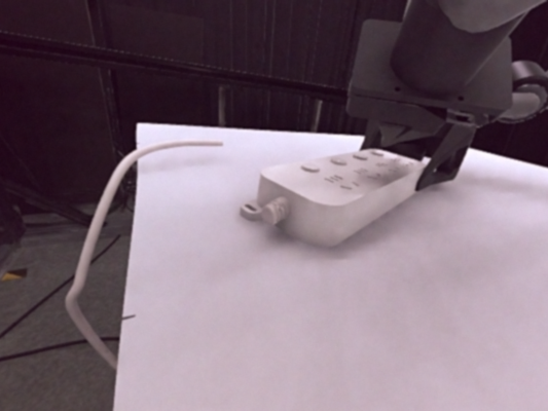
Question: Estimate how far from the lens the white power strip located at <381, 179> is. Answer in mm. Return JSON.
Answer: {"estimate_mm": 188}

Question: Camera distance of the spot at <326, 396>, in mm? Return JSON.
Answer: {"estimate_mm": 73}

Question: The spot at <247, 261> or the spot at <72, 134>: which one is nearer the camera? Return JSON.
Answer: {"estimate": "spot at <247, 261>"}

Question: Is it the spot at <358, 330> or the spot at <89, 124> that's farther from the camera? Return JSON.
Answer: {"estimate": "spot at <89, 124>"}

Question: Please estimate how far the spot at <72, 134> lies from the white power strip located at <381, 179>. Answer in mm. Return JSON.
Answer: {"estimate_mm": 1448}

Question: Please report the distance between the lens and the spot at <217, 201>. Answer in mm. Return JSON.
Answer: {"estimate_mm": 182}

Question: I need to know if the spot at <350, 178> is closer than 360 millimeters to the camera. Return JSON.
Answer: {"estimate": true}

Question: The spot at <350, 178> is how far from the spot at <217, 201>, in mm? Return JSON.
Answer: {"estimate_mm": 100}

